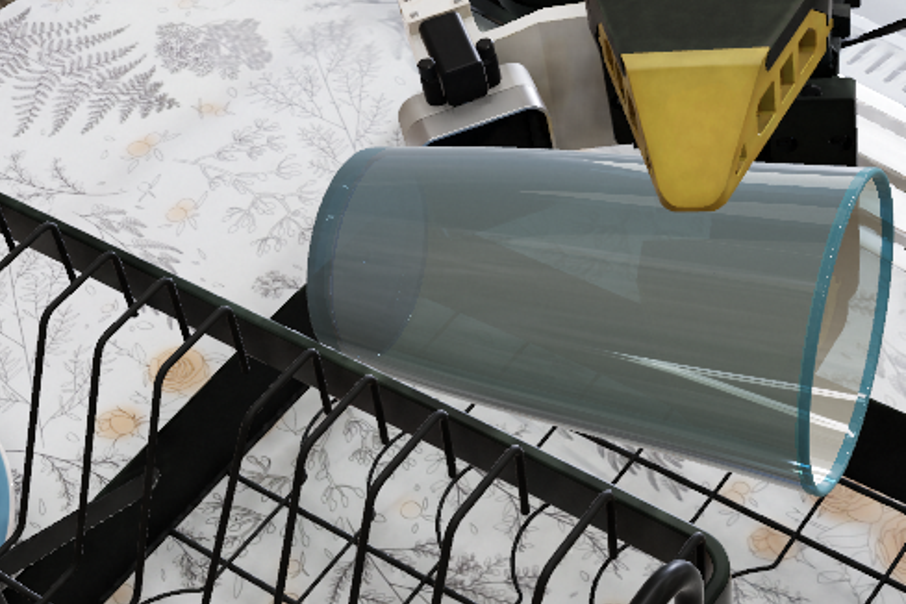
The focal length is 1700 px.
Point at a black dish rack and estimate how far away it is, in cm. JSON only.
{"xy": [78, 554], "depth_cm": 46.2}
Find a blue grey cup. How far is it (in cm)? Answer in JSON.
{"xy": [469, 304], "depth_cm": 43.6}
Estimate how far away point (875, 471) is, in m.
0.64
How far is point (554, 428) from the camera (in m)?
0.69
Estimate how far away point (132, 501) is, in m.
0.66
